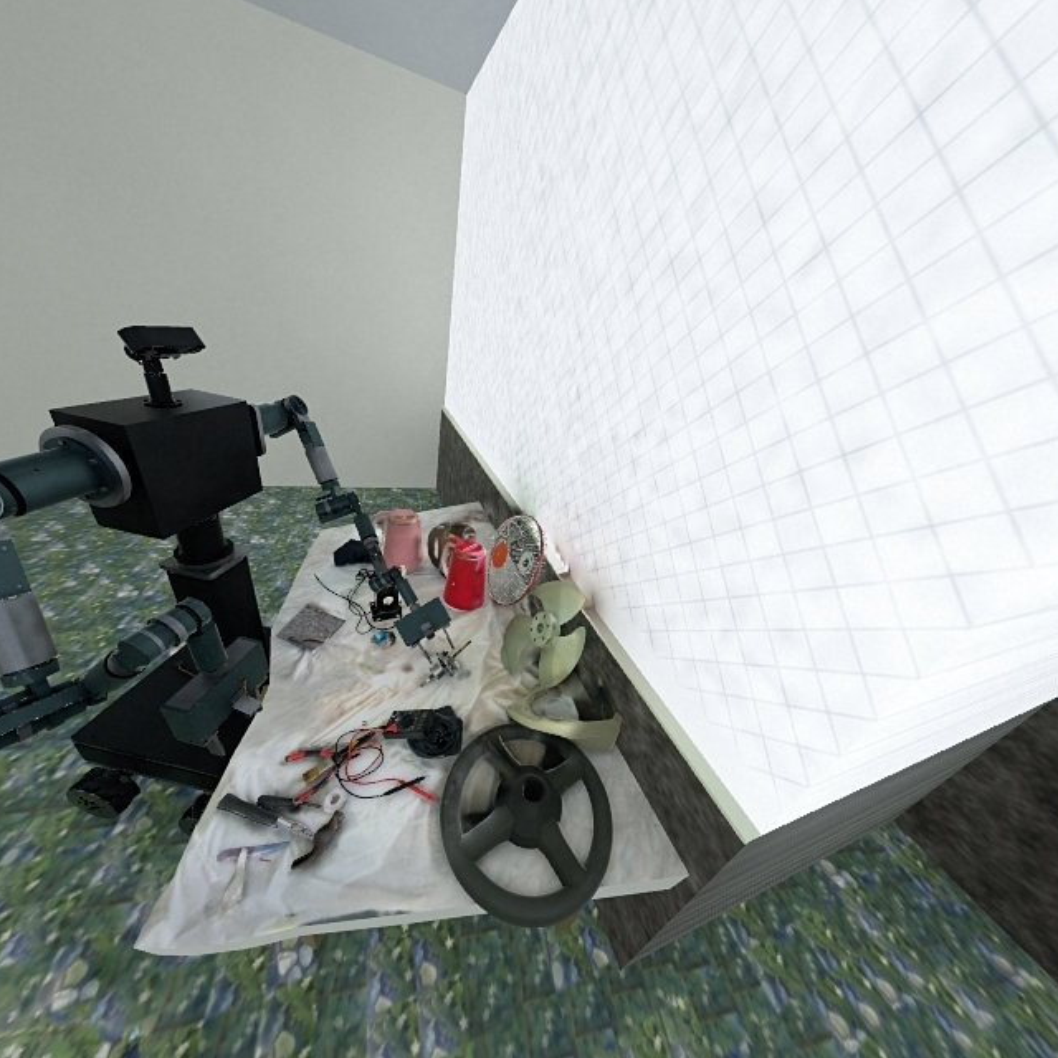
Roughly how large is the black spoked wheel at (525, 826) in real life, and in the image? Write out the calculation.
Physical size ≈ 38.9 cm
Edge pixels: (441, 799), (611, 855)
Apparent size = sqrt((611 - 441)^2 + (855 - 799)^2) = 179 px
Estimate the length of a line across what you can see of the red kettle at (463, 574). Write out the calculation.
Physical size ≈ 27.5 cm
Edge pixels: (463, 538), (463, 611)
Apparent size = 611 - 538 = 73 px
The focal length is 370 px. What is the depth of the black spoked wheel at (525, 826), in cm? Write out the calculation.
Depth = focal length * physical size / apparent size = 370 * 38.9 / 179 = 80.4 cm
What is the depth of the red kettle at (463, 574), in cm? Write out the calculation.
Depth = focal length * physical size / apparent size = 370 * 27.5 / 73 = 139.4 cm
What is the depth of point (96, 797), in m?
1.093
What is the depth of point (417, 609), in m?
1.135
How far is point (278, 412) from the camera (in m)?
1.178
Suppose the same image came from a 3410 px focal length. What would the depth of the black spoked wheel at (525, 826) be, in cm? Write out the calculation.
Depth = focal length * physical size / apparent size = 3410 * 38.9 / 179 = 741.1 cm
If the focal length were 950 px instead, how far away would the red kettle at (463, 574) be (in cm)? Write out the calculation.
Depth = focal length * physical size / apparent size = 950 * 27.5 / 73 = 357.9 cm
